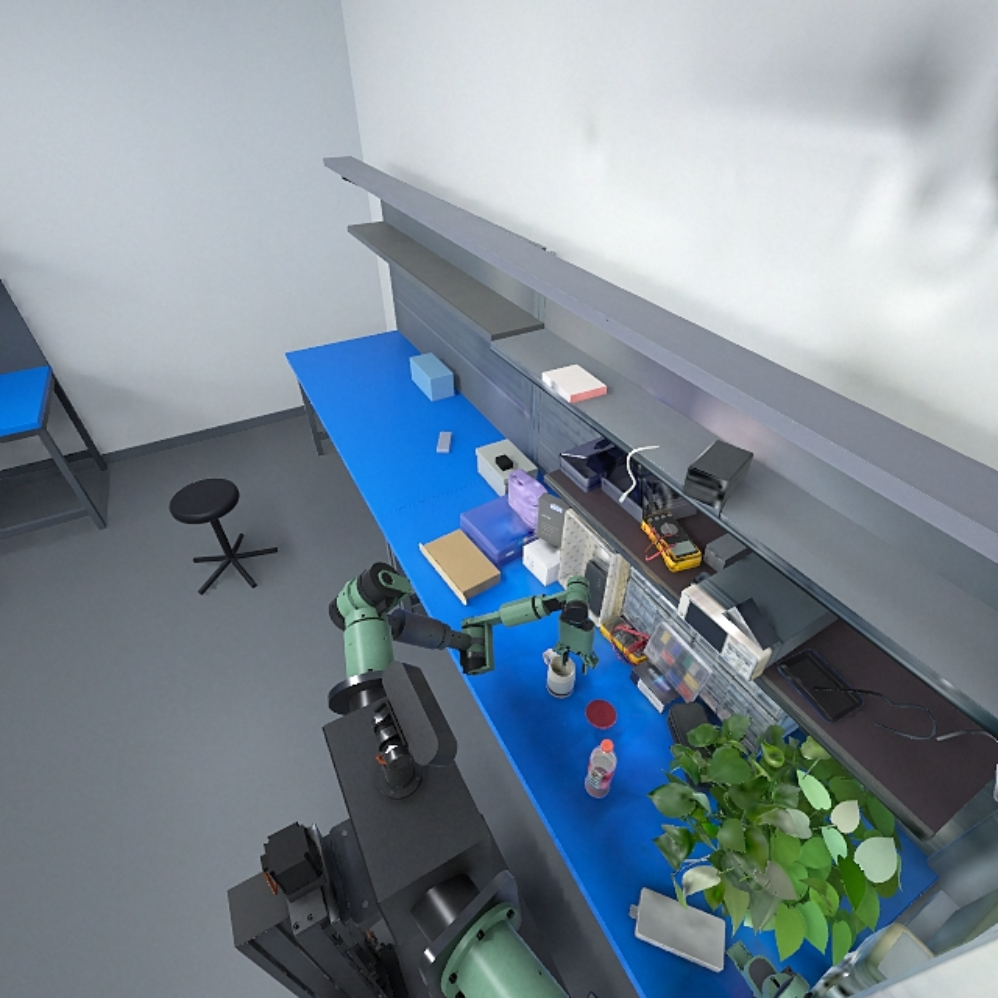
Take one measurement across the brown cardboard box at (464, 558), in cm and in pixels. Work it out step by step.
Real size ≈ 17.0 cm
Opposite edges: (442, 576), (477, 549)
Size in pixels = √((477 − 442)² + (576 − 549)²) = 44 px
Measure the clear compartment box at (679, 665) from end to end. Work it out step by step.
Real size ≈ 19.8 cm
Opposite edges: (651, 636), (701, 688)
Size in pixels = √((701 − 651)² + (688 − 636)²) = 72 px
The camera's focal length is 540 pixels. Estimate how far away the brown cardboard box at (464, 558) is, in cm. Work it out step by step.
Depth = focal length × real size / size in pixels = 540 × 17.0 / 44 = 208.6 cm
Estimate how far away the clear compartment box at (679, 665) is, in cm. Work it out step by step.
Depth = focal length × real size / size in pixels = 540 × 19.8 / 72 = 148.5 cm
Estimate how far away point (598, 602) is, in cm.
179.9
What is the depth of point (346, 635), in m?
1.074
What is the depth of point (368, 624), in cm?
107.1
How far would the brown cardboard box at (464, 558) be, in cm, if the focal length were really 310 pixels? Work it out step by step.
Depth = focal length × real size / size in pixels = 310 × 17.0 / 44 = 119.8 cm
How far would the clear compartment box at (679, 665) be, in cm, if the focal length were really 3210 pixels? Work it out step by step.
Depth = focal length × real size / size in pixels = 3210 × 19.8 / 72 = 882.8 cm
